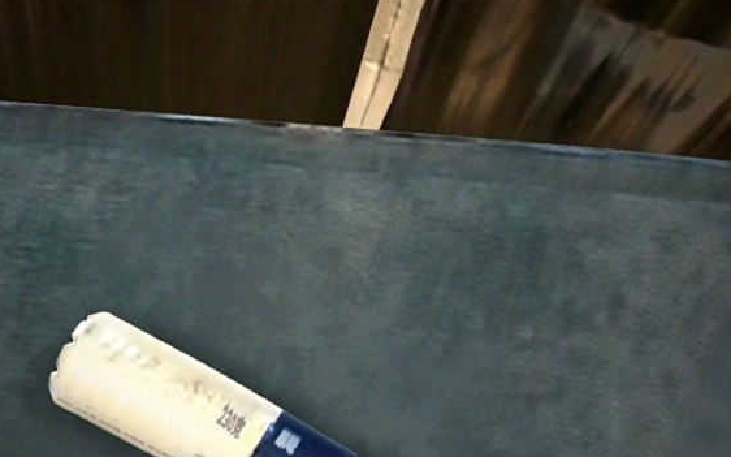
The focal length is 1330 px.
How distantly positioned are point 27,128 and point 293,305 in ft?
0.547

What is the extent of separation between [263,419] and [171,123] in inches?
7.09

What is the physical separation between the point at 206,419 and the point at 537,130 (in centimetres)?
48.4

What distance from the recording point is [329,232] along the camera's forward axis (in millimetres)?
701

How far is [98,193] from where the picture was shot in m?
0.690

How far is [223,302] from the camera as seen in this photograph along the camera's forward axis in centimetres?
67.8

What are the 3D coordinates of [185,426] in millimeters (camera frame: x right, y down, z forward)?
(-82, 90, 605)

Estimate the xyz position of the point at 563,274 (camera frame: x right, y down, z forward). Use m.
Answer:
(0.107, 0.024, 0.712)

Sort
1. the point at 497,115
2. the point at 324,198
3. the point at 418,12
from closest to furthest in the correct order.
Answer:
the point at 324,198
the point at 418,12
the point at 497,115

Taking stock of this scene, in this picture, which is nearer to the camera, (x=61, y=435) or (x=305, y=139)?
(x=61, y=435)

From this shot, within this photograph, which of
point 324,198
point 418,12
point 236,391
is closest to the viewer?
point 236,391

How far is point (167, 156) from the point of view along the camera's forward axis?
2.302 feet

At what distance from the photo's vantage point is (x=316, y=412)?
663 mm

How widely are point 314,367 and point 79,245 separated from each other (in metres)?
0.135

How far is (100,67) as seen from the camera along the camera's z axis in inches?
40.38

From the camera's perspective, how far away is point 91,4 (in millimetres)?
936

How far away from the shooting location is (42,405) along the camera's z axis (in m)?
0.645

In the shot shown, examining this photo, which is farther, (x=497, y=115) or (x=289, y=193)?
(x=497, y=115)

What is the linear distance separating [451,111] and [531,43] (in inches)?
6.23

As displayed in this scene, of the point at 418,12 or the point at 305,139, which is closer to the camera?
the point at 305,139

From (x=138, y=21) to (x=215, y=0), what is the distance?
0.058m

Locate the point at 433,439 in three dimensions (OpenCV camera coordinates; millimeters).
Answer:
(34, 106, 666)

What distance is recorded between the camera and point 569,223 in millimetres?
724
